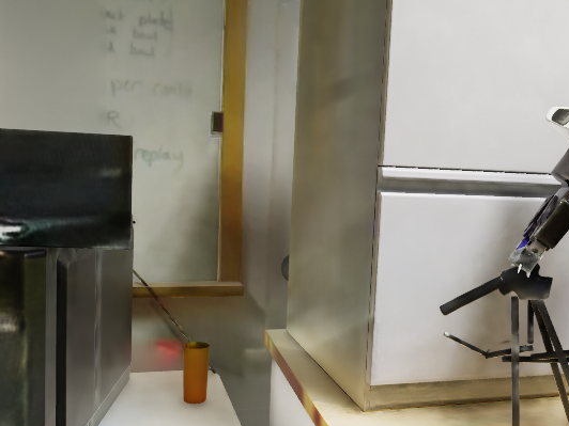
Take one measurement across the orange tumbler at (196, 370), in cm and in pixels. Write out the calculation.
True size ~ 13.0 cm
Edge pixels: (196, 341), (196, 403)
Size in pixels = 403 - 341 = 62 px
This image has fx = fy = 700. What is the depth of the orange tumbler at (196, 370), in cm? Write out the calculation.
Distance from the camera = focal length * true size / size in pixels = 700 * 13.0 / 62 = 146.8 cm
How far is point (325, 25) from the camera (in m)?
1.193
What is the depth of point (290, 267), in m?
1.397
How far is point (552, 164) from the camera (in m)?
1.025
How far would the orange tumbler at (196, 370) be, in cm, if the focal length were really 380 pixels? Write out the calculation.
Distance from the camera = focal length * true size / size in pixels = 380 * 13.0 / 62 = 79.7 cm
